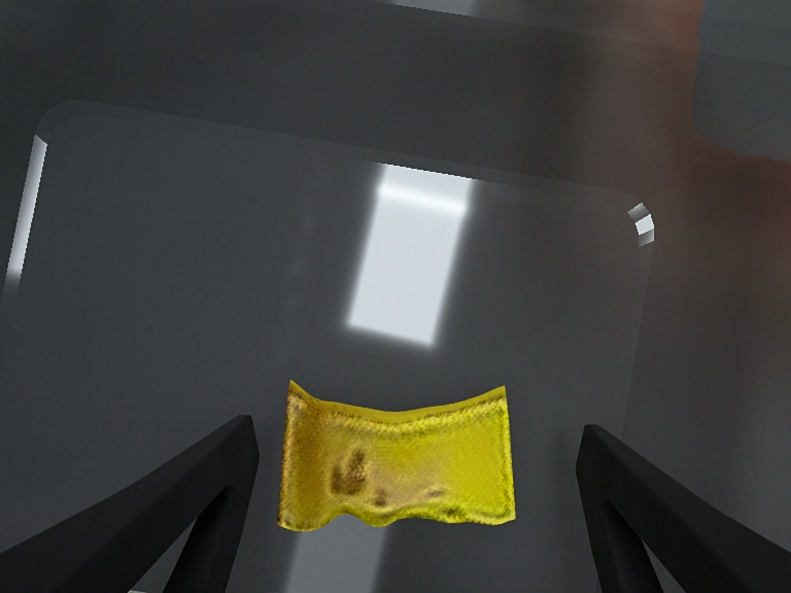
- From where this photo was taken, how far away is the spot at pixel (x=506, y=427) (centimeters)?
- About 11.4 centimetres.
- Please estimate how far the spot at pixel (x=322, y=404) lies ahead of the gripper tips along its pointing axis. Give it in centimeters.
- About 0.9 centimetres.
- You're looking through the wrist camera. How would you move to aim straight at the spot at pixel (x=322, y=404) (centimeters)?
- Left 2.3 centimetres, then up 0.2 centimetres.
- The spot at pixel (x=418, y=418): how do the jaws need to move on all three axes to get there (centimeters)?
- Right 0.1 centimetres, then up 0.2 centimetres, then forward 0.6 centimetres.
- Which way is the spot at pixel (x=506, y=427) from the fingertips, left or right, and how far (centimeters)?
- Right 2.2 centimetres.
